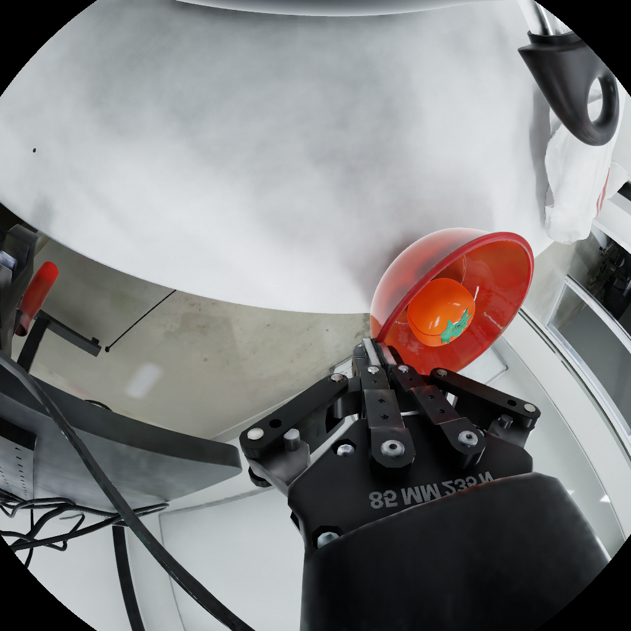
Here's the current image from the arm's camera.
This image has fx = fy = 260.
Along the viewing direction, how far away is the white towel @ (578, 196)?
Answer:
about 16.0 cm
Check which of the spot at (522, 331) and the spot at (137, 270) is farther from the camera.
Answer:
the spot at (522, 331)
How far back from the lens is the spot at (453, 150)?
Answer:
about 15.5 cm
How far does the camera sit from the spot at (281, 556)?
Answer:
about 109.8 cm
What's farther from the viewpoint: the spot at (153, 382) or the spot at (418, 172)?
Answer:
the spot at (153, 382)
